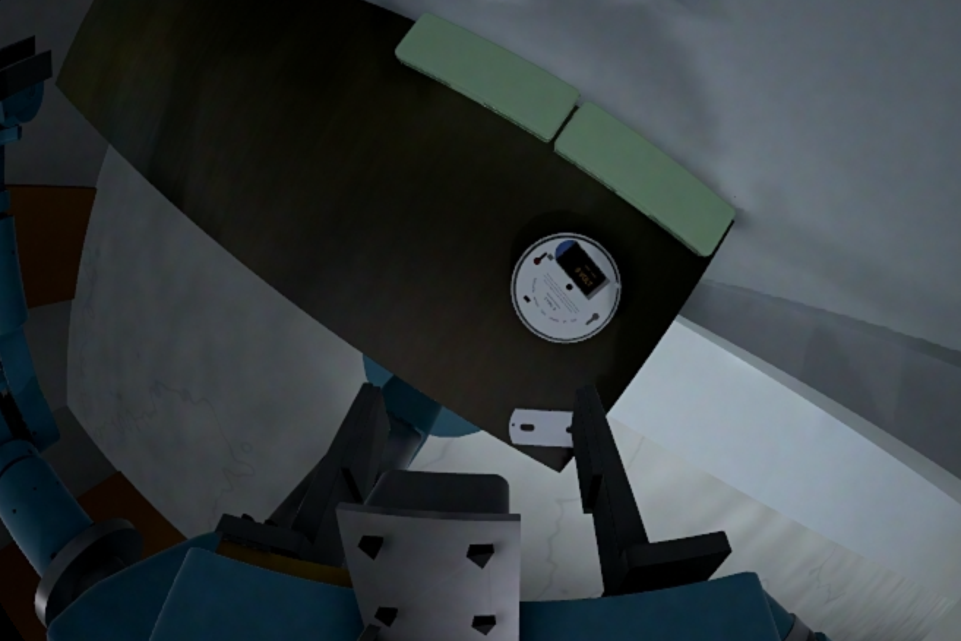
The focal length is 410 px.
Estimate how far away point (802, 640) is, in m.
0.125
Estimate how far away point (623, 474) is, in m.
0.108
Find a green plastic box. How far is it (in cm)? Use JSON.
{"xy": [467, 51], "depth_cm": 34.3}
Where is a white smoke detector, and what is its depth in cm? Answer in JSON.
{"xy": [536, 287], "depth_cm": 37.0}
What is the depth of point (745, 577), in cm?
6.5
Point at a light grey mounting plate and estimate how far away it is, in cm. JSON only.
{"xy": [558, 433], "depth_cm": 42.5}
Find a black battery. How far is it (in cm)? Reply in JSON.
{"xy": [593, 277], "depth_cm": 36.7}
